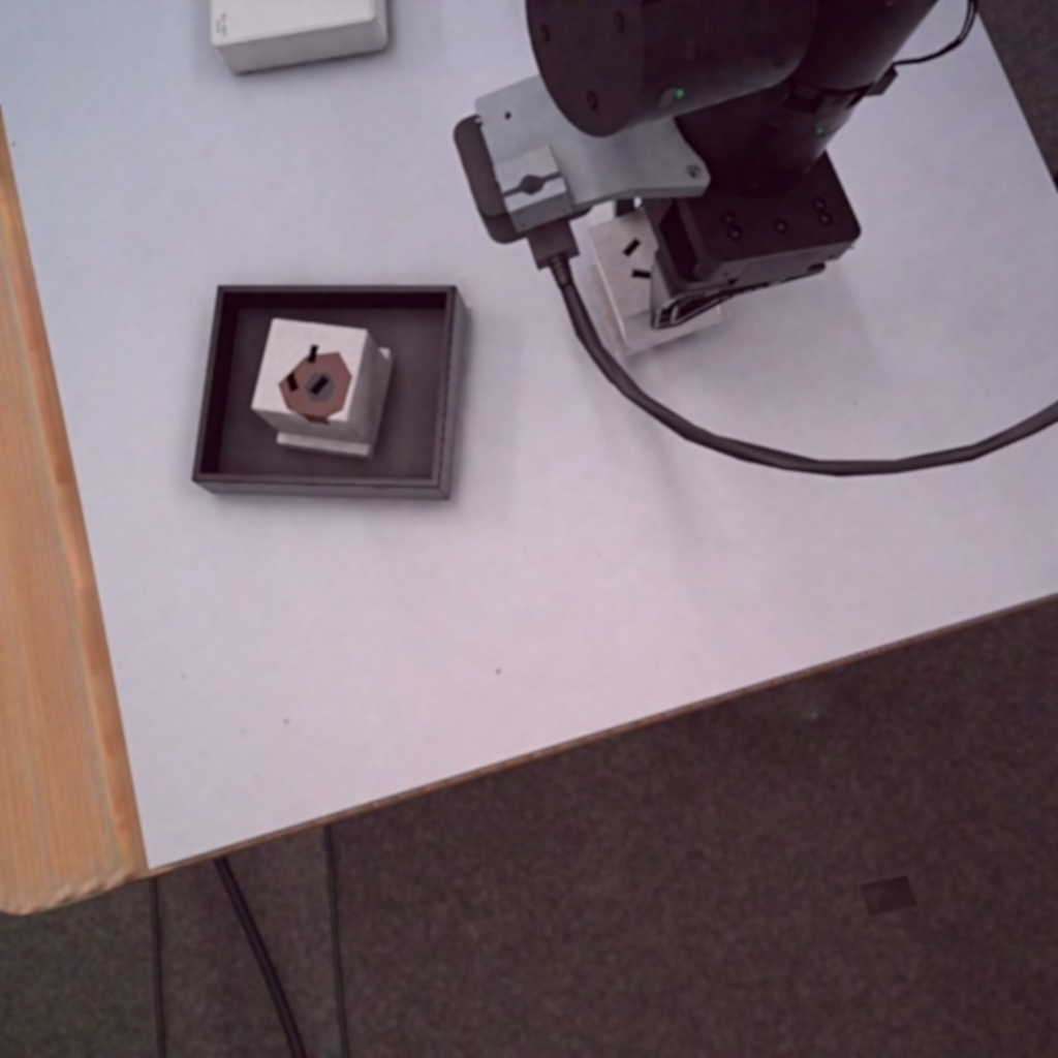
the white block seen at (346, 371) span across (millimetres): 61
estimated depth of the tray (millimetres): 536
